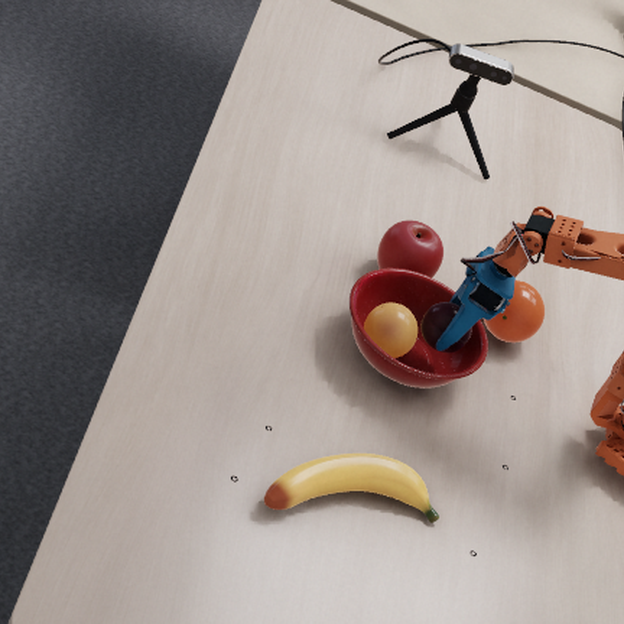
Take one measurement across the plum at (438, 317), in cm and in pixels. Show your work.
Actual size ~ 4.8 cm
Endpoints: (426, 340), (447, 302)
Size in pixels = sqrt((447 - 426)**2 + (340 - 302)**2) = 43 px
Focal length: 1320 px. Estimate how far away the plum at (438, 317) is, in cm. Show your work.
Distance from the camera = focal length * actual size / size in pixels = 1320 * 4.8 / 43 = 147.3 cm
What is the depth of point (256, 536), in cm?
120.9
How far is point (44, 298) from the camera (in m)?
2.350
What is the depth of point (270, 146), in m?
1.651
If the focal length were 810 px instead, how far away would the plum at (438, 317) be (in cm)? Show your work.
Distance from the camera = focal length * actual size / size in pixels = 810 * 4.8 / 43 = 90.4 cm
